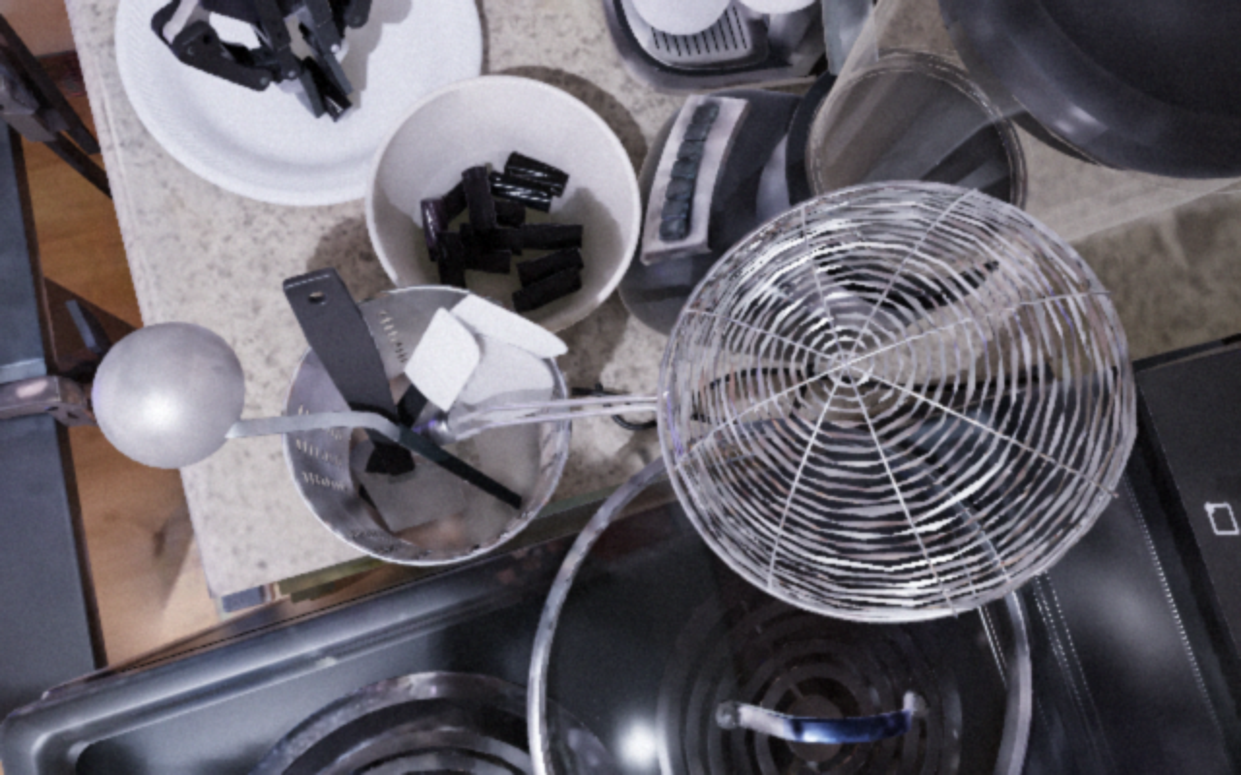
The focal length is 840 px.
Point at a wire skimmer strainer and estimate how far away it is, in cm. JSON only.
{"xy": [443, 434], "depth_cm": 41.6}
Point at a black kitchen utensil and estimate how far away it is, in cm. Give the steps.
Position in the image: (338, 318)
Edges: (320, 362), (372, 336)
Size in the image = sqrt((372 - 320)**2 + (362 - 336)**2) = 58 px
Actual size ~ 2.4 cm
Depth = focal length * actual size / size in the image = 840 * 2.4 / 58 = 34.8 cm
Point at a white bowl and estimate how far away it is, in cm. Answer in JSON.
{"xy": [433, 124], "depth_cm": 49.8}
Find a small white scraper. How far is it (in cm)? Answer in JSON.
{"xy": [433, 365], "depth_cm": 37.3}
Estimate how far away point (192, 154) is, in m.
0.510
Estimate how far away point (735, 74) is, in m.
0.594
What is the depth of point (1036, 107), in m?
0.238
